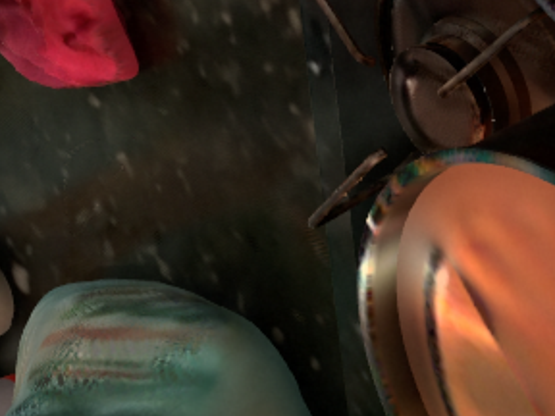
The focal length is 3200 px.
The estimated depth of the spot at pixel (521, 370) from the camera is 1.15 m.
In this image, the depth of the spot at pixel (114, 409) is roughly 1.59 m.
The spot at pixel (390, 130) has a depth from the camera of 1.44 m.
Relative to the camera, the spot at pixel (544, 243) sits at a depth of 1.11 m.
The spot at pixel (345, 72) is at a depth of 1.45 m.
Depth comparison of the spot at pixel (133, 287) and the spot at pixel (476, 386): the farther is the spot at pixel (133, 287).
